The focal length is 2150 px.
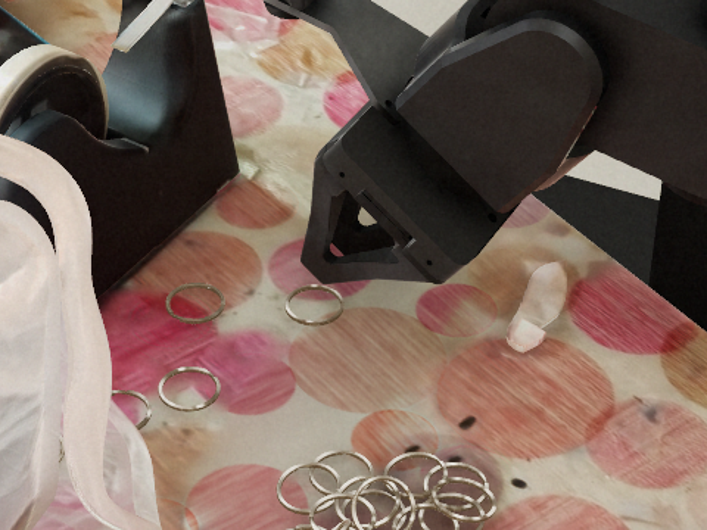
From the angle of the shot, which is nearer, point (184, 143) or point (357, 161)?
point (357, 161)

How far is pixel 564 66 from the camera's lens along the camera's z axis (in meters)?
0.72

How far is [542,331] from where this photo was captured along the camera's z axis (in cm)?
87.1

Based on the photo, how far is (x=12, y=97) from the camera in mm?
830

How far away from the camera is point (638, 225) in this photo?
1.75 meters

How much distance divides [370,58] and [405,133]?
1.24 inches

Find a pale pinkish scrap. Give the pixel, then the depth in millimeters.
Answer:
[542,305], 889 millimeters

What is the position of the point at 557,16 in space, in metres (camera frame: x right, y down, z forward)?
(0.068, -0.083, 0.715)

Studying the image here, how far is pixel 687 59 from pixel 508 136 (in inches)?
2.90

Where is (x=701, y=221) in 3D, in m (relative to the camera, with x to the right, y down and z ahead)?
(0.216, -0.027, 1.334)

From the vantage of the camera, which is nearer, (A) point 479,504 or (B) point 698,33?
(B) point 698,33

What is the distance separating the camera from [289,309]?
888 mm

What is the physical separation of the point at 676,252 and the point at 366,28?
1.954 ft

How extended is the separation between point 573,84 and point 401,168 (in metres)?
0.09

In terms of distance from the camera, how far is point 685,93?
71.1 centimetres

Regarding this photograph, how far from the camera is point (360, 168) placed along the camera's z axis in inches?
30.38

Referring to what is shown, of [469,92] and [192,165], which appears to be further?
[192,165]

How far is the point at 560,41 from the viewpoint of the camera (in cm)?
71.3
